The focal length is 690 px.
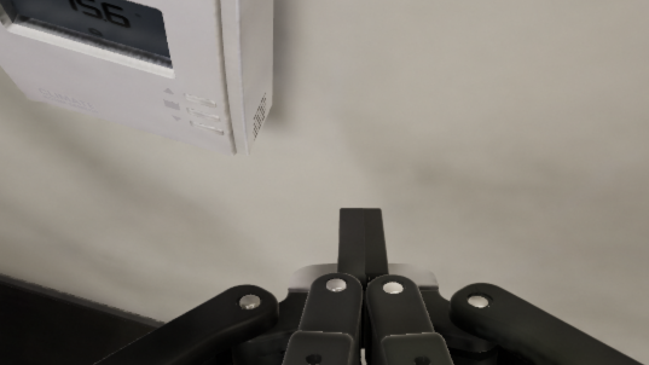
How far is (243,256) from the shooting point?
496mm

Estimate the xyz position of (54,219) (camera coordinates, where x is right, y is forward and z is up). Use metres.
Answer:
(-0.219, 0.566, -0.030)

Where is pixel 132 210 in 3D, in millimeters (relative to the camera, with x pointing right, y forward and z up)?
(-128, 462, -19)

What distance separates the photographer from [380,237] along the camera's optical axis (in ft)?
0.582

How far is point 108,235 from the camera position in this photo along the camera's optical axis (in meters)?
0.564

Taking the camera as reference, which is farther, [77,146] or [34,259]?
[34,259]

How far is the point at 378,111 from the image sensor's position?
0.753ft

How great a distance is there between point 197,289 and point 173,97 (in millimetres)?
519

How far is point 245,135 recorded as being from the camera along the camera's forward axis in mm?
221

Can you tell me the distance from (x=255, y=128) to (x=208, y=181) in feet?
0.425

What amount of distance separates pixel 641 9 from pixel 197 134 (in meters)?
0.138

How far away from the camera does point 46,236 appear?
2.149 ft

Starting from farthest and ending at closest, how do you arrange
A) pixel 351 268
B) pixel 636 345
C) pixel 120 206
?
pixel 120 206 → pixel 636 345 → pixel 351 268

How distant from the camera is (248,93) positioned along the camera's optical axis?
19.9cm

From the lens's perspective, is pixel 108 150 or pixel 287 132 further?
pixel 108 150

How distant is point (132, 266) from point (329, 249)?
0.331 metres

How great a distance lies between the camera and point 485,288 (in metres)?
0.151

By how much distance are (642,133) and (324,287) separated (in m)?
0.107

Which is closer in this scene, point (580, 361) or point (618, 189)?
point (580, 361)

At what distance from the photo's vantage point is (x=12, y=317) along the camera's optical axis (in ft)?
3.898

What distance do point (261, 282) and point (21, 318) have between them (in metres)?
0.792

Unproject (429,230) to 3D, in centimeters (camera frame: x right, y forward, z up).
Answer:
(5.0, 32.7, -2.3)

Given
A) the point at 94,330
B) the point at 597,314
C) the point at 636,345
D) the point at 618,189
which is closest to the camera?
the point at 618,189
